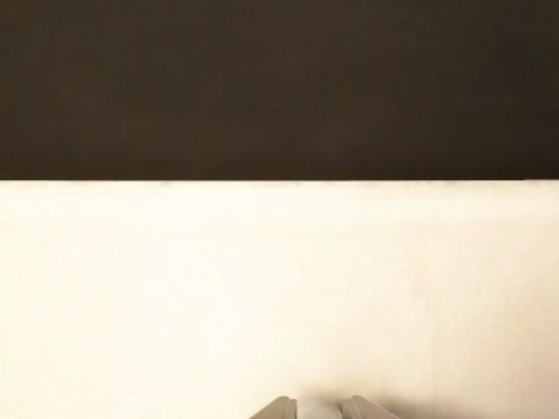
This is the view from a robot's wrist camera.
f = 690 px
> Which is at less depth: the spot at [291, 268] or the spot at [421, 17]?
spot at [291, 268]
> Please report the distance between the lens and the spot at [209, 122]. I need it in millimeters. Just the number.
127
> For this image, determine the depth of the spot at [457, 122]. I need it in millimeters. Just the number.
125
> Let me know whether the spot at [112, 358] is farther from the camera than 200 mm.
no
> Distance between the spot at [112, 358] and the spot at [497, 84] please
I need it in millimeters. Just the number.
85
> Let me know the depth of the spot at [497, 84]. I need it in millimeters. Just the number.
125
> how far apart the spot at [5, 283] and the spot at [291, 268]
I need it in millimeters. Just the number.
46
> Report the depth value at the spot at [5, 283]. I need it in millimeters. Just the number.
106
